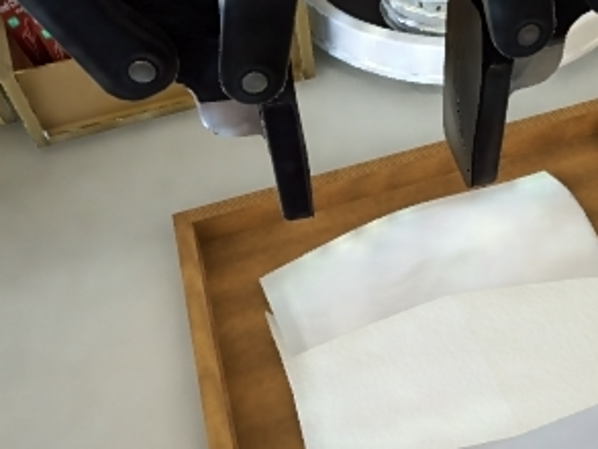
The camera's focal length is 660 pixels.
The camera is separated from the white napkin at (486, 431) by 246 millimetres.
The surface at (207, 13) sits 119 millimetres from the camera.
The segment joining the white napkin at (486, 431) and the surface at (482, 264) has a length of 72 millimetres.
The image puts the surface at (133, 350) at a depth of 301 millimetres.
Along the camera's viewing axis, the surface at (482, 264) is 288 millimetres out.
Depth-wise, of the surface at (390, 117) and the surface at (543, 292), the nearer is the surface at (543, 292).
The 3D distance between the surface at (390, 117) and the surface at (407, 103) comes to 15 millimetres.
